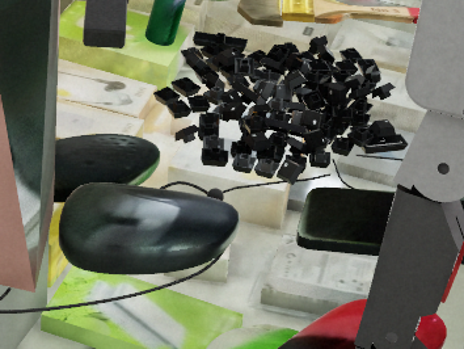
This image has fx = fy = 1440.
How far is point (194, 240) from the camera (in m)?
1.069
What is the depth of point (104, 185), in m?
1.109
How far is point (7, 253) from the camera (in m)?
1.019
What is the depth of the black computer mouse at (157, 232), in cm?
107.0
